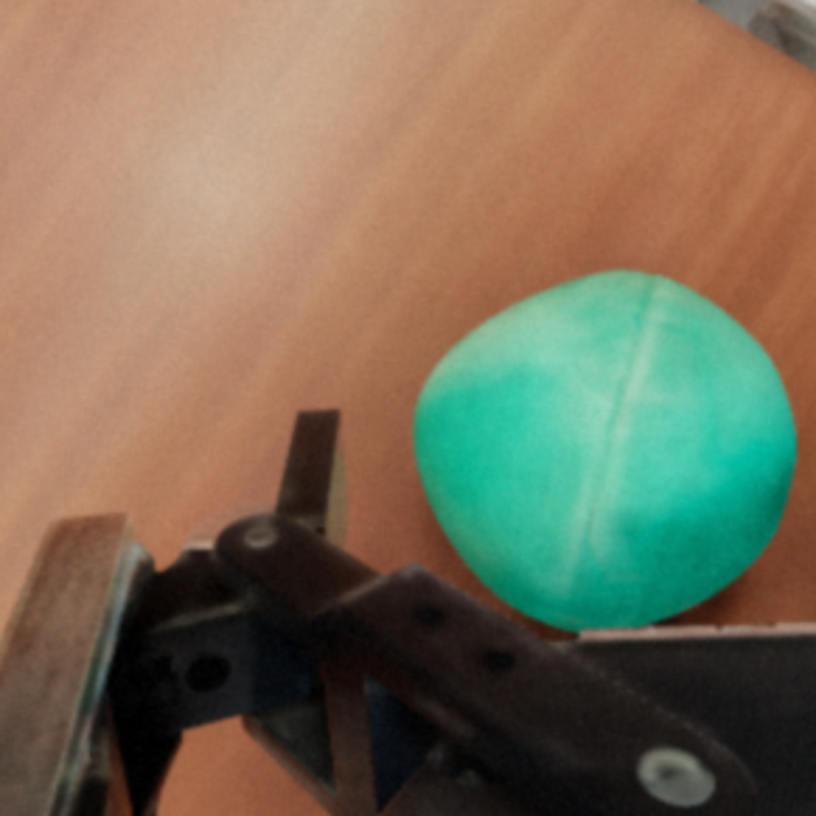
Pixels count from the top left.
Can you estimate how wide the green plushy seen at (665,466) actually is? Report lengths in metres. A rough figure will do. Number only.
0.06

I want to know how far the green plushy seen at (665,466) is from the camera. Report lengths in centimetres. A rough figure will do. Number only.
14

